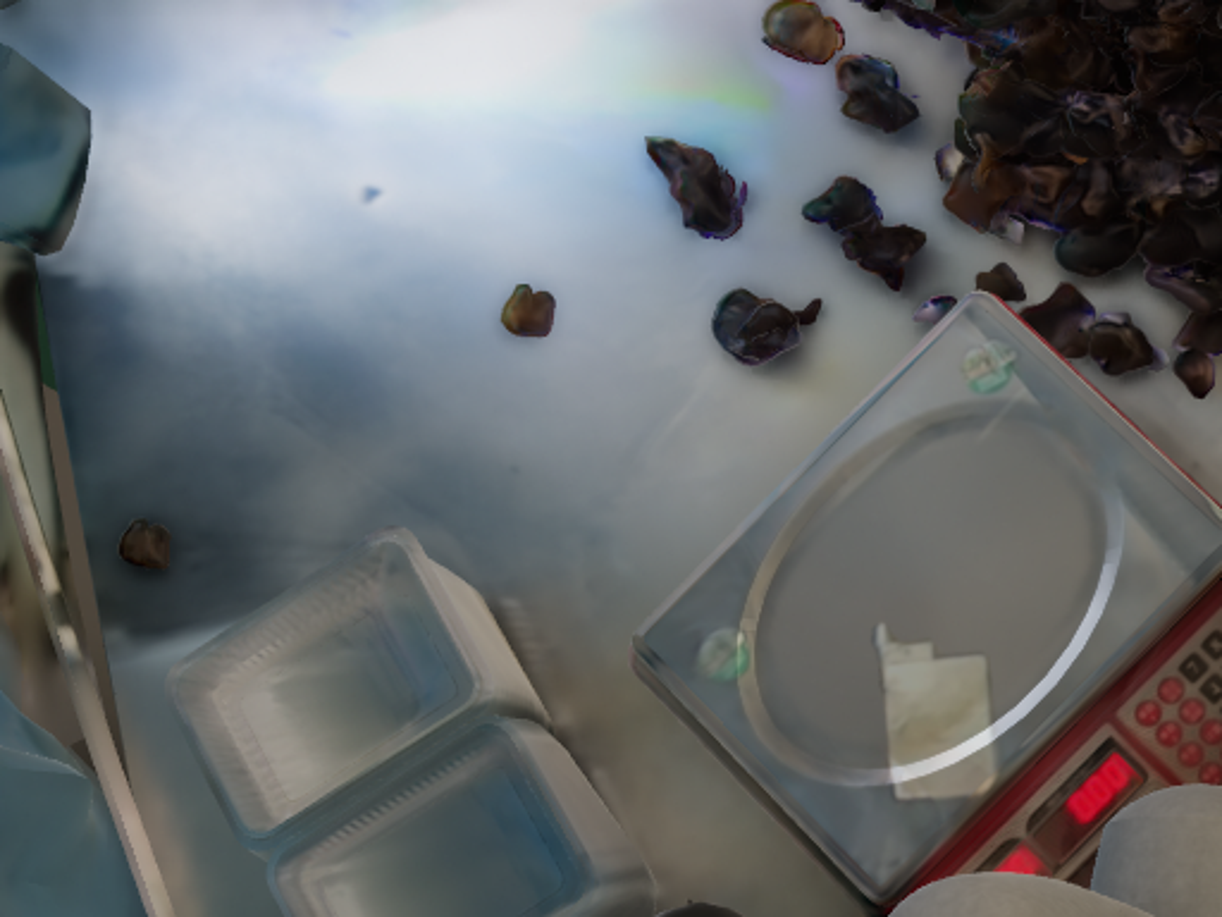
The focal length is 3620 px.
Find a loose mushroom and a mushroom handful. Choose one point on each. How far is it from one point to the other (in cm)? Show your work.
Loose mushroom: pixel (700, 213), depth ≈ 227.2 cm
Mushroom handful: pixel (1170, 122), depth ≈ 213.9 cm
Difference in the image plane ≈ 27.8 cm
Depth difference = 227.2 - 213.9 = 13.3 cm
Distance = sqrt(difference in the image plane^2 + depth difference^2) = sqrt(27.8^2 + 13.3^2) = 30.8 cm
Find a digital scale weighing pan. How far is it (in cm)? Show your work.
Location: (896, 543)
Edges: (754, 779), (1116, 412)
Size in pixels = sqrt((1116 - 754)^2 + (779 - 412)^2) = 515 px
Physical size ≈ 29.2 cm
Depth = focal length * physical size / size in pixels = 3620 * 29.2 / 515 = 205.3 cm
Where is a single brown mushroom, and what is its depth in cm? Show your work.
Location: (538, 321)
Edges: (501, 310), (553, 310)
Size in pixels = 553 - 501 = 52 px
Physical size ≈ 3.3 cm
Depth = focal length * physical size / size in pixels = 3620 * 3.3 / 52 = 229.7 cm
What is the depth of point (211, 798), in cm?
228.7
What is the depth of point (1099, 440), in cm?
204.8
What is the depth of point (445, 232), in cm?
233.6
